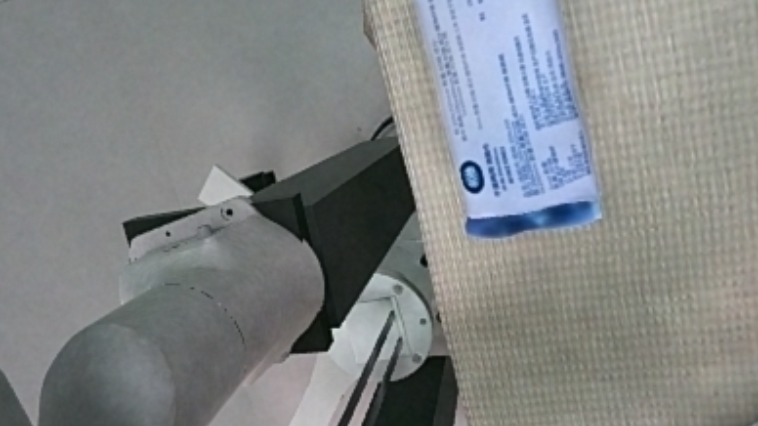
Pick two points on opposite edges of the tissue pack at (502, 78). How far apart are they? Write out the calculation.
Actual size ≈ 9.7 cm
Edges: (435, 92), (570, 65)
Size in pixels = sqrt((570 - 435)^2 + (92 - 65)^2) = 138 px
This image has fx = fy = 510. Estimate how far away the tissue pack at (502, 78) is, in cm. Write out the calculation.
Distance from the camera = focal length * actual size / size in pixels = 510 * 9.7 / 138 = 35.8 cm
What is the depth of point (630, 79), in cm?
44.0
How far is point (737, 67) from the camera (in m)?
0.421
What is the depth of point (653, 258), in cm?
47.0
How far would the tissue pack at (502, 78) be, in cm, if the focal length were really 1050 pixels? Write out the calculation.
Distance from the camera = focal length * actual size / size in pixels = 1050 * 9.7 / 138 = 73.8 cm
